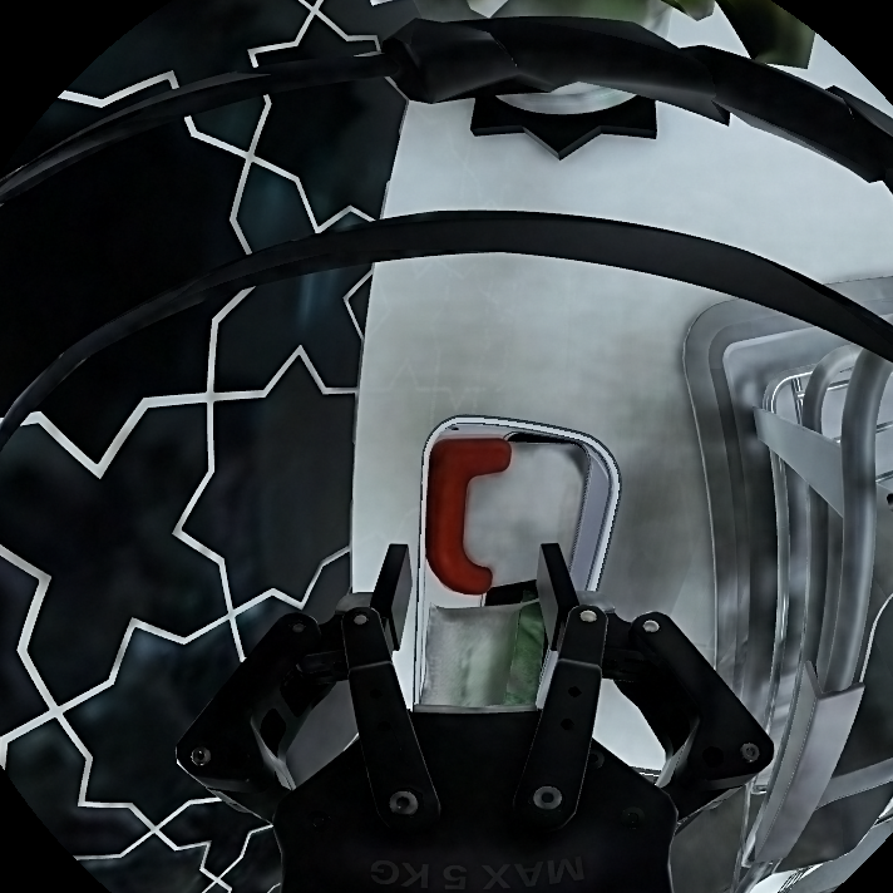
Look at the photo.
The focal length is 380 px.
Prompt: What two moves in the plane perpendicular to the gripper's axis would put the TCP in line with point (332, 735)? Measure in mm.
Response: left: 120 mm / down: 220 mm

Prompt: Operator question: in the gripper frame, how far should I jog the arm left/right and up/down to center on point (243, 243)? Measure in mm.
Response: left: 97 mm / up: 131 mm

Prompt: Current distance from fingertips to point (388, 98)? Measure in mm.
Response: 278 mm

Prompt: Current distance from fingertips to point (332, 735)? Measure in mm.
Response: 252 mm

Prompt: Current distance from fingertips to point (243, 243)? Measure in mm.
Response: 165 mm

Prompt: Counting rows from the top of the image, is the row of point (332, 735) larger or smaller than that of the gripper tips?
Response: larger

